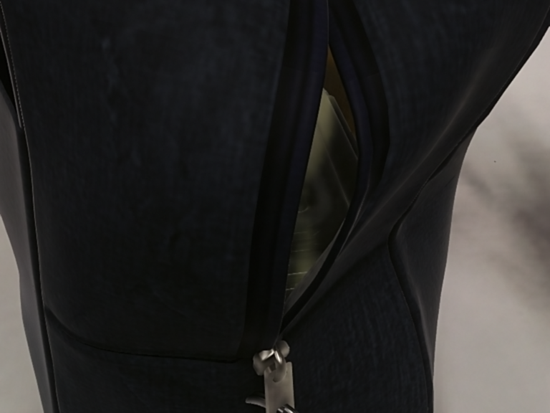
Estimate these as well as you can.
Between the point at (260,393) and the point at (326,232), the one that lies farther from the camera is the point at (326,232).
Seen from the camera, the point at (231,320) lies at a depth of eighty-six millimetres.
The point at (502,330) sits two hundred eight millimetres from the camera.
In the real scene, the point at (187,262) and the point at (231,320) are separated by fifteen millimetres, point to point.
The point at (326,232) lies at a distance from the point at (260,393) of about fifty-three millimetres.
